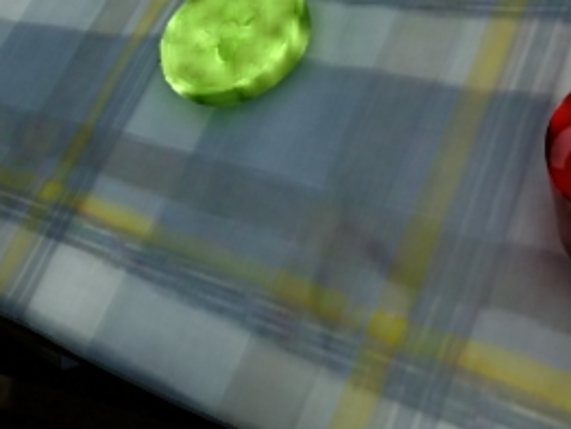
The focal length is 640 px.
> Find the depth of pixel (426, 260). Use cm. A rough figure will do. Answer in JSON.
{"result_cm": 13}
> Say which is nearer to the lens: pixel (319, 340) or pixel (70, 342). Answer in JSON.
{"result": "pixel (319, 340)"}
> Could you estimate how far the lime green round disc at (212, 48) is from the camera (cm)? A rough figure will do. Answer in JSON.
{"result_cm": 18}
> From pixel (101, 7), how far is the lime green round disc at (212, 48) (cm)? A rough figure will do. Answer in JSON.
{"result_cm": 7}
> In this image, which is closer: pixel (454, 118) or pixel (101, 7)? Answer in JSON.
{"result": "pixel (454, 118)"}
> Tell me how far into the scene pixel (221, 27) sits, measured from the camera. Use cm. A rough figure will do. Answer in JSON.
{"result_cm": 18}
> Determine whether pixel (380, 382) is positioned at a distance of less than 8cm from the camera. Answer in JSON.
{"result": false}
